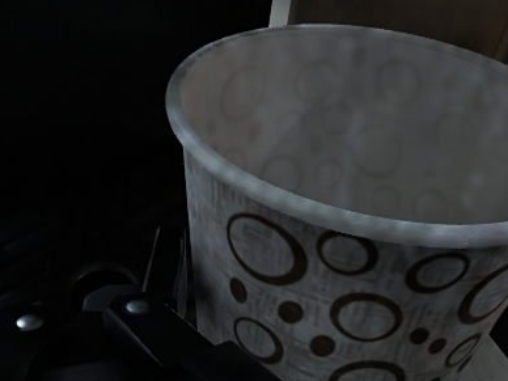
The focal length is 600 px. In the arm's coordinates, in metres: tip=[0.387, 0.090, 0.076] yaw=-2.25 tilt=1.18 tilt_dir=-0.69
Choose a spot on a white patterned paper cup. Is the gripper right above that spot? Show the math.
White patterned paper cup: at (314, 161)
Spot straight below the gripper: (294, 358)
Gap right in the image ≈ -0.002 m
Gap up in the image ≈ 0.027 m
Image right, in the arm's axes = (cos(yaw), sin(yaw)) = (cos(-2.25), sin(-2.25)) = (-0.628, -0.778)
Image up, in the arm's axes = (-sin(yaw), cos(yaw)) = (0.778, -0.628)
Move = gap right × image right + gap up × image up = -0.002 × (-0.628, -0.778) + 0.027 × (0.778, -0.628) = (0.022, -0.015) m
New position = tip + move = (0.387, 0.090) + (0.022, -0.015) = (0.409, 0.075) m
Length of the move = √(0.022² + (-0.015)²) = 0.027 m
Lined up (within 0.02 m)? 0.027 ≥ 0.02, so no
